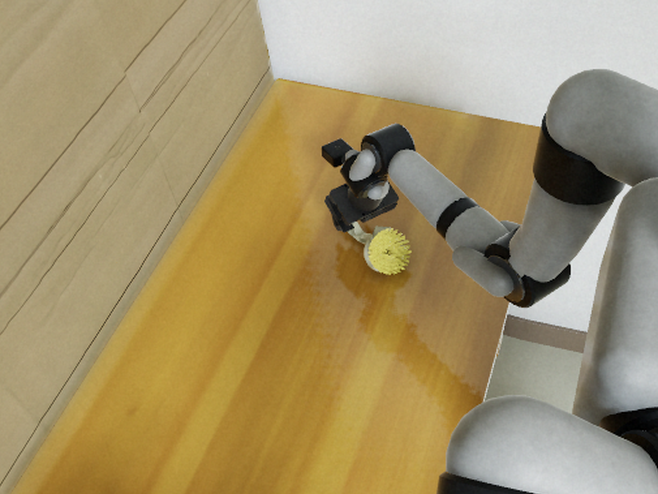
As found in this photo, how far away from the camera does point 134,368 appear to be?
1.15 metres

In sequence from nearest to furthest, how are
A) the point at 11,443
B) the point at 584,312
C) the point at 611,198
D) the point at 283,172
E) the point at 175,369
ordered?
the point at 611,198 < the point at 11,443 < the point at 175,369 < the point at 283,172 < the point at 584,312

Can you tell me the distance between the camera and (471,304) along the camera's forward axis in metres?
1.16

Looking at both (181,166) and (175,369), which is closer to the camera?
(175,369)

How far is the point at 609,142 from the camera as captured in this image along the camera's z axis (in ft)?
1.98

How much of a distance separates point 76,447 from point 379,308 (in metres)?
0.51

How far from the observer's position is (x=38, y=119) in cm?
93.5

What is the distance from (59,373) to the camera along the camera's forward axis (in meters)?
1.09

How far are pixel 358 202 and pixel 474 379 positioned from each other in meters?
0.33

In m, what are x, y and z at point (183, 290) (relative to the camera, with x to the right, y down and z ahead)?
(-0.252, 0.074, 1.240)

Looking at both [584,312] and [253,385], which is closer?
[253,385]

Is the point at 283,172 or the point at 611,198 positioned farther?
the point at 283,172

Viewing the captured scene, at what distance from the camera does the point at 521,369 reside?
190.8cm

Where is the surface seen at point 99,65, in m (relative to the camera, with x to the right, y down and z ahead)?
(-0.327, -0.259, 1.027)

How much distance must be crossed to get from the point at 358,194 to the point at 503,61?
45.7 cm

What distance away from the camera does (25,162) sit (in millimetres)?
929

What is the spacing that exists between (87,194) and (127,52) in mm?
222

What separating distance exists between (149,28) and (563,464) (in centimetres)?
95.4

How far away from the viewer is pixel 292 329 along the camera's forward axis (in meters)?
1.17

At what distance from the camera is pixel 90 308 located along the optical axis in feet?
3.71

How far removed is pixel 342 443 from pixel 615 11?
0.81 metres

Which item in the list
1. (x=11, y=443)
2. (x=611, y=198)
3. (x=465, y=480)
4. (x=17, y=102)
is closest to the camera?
(x=465, y=480)

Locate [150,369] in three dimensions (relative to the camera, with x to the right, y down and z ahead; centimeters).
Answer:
(-28.4, 19.5, 114.5)
